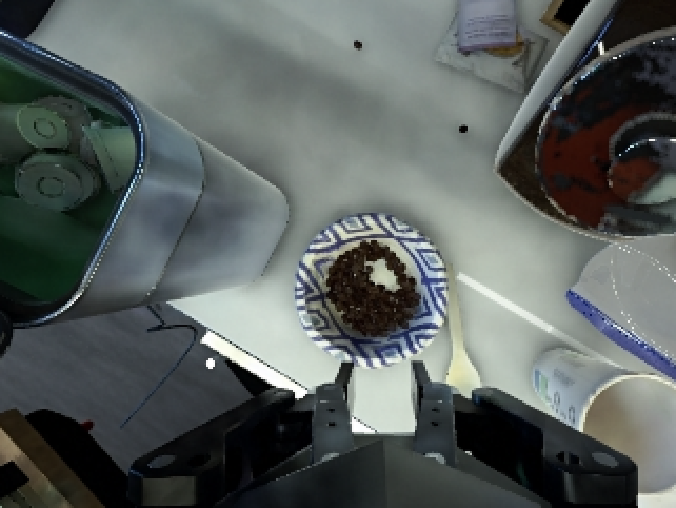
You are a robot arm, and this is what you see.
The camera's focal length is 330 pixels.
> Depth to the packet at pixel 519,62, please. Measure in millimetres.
328 millimetres.
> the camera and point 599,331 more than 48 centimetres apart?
No.
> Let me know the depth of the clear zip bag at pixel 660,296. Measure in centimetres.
26.0 centimetres.
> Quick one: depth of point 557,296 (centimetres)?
32.3 centimetres.
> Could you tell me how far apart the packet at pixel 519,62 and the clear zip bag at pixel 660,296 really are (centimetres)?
27.4 centimetres.
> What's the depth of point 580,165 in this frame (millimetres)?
198 millimetres.
